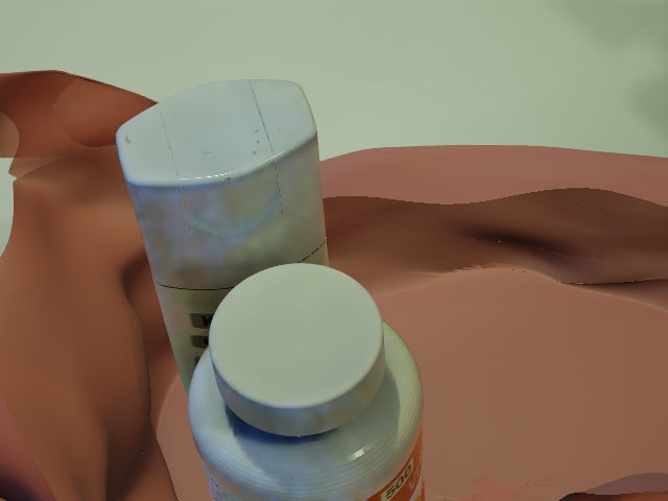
(1) What's the depth to the surface at (x=386, y=377)?
Solution: 36.3 cm
(2) Estimate the distance between the camera and the surface at (x=189, y=145).
Solution: 35.9 cm
(3) depth of the surface at (x=434, y=142)
Solution: 51.3 cm
(4) Is it the surface at (x=207, y=29) or the surface at (x=302, y=97) that's closer to the camera?
Solution: the surface at (x=302, y=97)
(5) Report the point-to-point distance between the surface at (x=195, y=421) and the surface at (x=302, y=97).
Solution: 8.0 cm
(6) If I'm looking through this camera, how far away is the surface at (x=313, y=494)?
Solution: 35.2 cm
